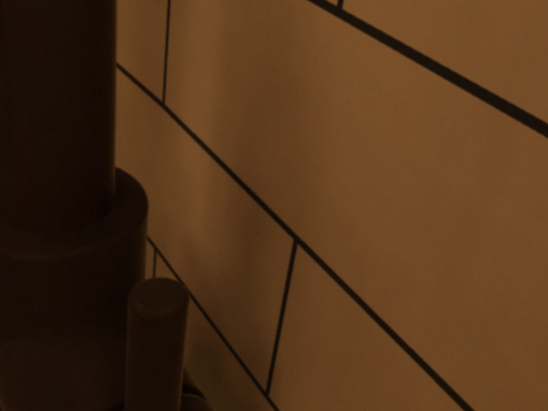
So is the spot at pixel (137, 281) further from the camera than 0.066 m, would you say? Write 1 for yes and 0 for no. 1
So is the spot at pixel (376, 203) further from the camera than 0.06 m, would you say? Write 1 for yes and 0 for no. 1
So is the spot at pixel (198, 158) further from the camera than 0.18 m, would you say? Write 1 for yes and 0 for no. 0
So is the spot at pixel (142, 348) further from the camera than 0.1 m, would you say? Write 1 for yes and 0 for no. 0
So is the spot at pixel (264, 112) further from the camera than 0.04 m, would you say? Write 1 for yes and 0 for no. 1
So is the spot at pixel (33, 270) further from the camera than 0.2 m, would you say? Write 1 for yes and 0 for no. 0
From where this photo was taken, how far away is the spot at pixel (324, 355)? 0.106 m.
